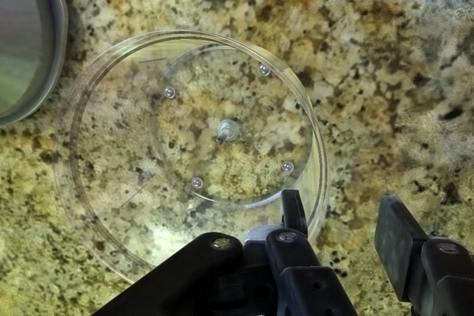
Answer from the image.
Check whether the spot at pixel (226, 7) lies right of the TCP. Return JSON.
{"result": false}
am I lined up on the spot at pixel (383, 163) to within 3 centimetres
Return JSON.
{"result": false}
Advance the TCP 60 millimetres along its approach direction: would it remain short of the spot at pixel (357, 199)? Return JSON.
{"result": true}
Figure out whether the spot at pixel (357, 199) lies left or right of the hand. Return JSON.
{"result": "right"}
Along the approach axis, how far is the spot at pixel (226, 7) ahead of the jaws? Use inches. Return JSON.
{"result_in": 5.4}
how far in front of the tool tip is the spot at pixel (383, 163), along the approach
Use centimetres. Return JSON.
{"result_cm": 12.4}
